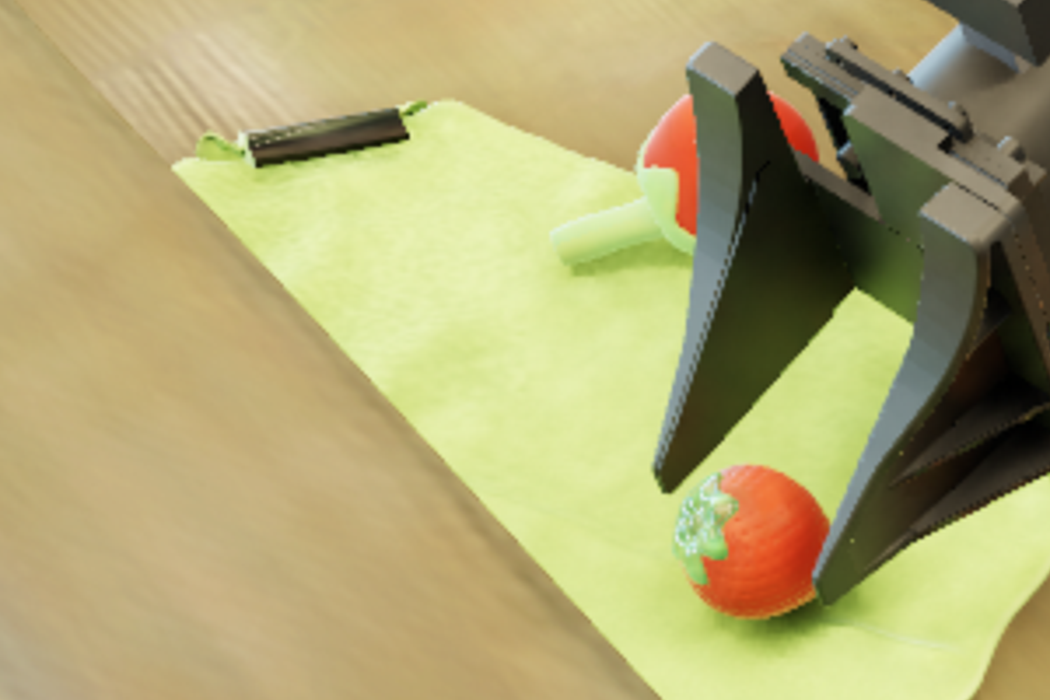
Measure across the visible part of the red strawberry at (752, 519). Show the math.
Real size ≈ 4.0 cm
Edges: (732, 615), (765, 465)
Size in pixels = √((765 - 732)² + (615 - 465)²) = 154 px
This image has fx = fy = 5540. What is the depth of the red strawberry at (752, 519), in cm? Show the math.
Distance from the camera = focal length × real size / size in pixels = 5540 × 4.0 / 154 = 143.9 cm
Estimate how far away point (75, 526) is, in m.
1.306
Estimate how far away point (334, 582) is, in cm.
129.1
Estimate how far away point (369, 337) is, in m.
1.559
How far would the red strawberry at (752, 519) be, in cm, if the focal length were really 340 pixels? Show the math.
Distance from the camera = focal length × real size / size in pixels = 340 × 4.0 / 154 = 8.8 cm
